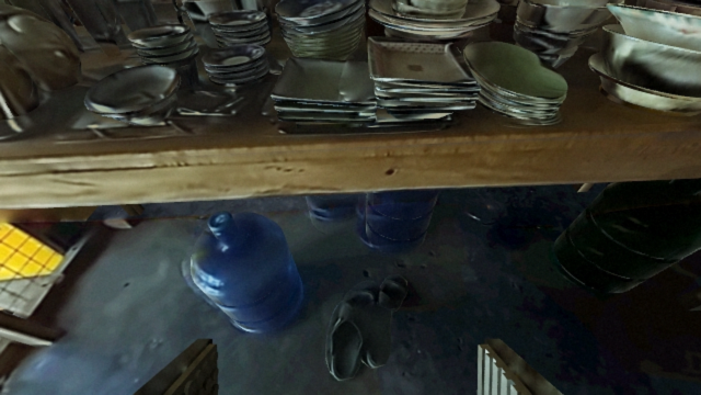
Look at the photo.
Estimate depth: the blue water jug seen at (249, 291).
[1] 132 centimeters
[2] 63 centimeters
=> 2
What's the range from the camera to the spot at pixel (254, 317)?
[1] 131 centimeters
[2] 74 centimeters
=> 2
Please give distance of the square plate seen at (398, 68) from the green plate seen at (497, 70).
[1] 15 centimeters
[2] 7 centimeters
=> 1
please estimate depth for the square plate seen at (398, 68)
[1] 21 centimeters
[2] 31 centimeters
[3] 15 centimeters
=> 2
